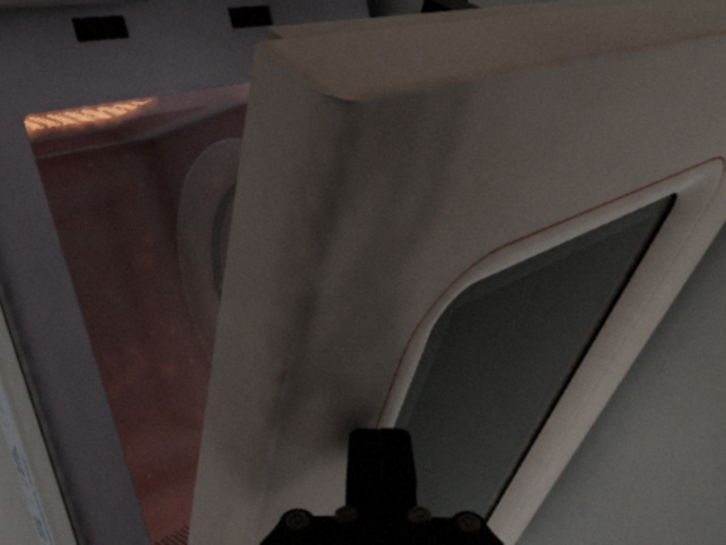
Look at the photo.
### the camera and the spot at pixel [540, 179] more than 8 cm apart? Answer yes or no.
Yes

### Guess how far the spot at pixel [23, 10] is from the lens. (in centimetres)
Approximately 30.9 cm

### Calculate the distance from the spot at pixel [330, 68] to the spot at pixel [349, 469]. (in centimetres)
Approximately 9.5 cm

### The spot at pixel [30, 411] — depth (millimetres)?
Approximately 309 mm

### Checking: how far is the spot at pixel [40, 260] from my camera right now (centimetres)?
Approximately 31.3 cm

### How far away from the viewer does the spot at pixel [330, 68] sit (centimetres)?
Approximately 11.4 cm

